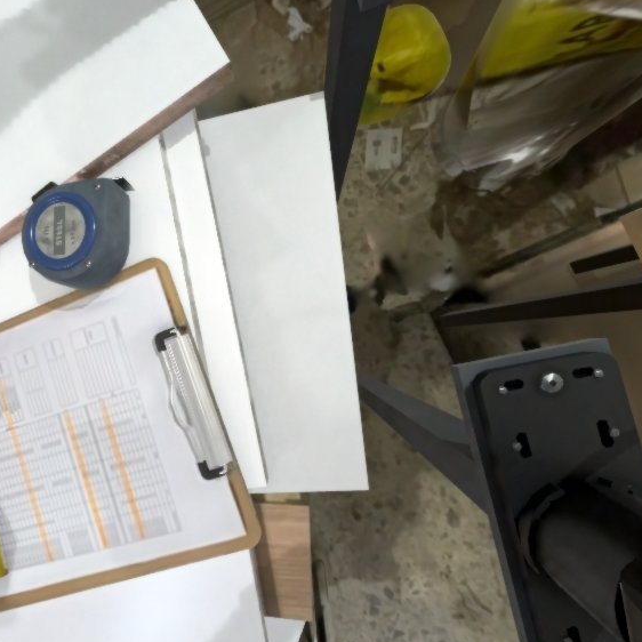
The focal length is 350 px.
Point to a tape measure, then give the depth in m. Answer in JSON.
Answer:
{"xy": [86, 254], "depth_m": 0.200}

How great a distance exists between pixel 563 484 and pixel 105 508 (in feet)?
0.99

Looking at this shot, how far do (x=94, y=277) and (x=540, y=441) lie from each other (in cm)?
29.7

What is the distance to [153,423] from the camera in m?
0.23

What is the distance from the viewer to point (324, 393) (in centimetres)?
30.7

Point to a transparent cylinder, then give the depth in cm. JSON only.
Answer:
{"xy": [545, 74], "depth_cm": 93.8}

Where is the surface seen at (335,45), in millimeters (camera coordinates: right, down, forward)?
(-4, -298, 426)

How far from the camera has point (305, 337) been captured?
0.31m

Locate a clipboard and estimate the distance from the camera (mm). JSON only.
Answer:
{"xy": [56, 464], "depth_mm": 222}

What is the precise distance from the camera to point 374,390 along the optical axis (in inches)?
29.15

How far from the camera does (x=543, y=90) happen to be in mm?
975

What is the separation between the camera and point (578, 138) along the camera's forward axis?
118.1 cm

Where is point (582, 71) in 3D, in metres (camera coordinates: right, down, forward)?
(0.461, -0.476, 0.901)

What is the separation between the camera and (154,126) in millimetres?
243

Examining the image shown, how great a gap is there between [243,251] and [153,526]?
0.24 metres

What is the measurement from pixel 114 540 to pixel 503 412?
0.28m

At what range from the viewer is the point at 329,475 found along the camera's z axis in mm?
303
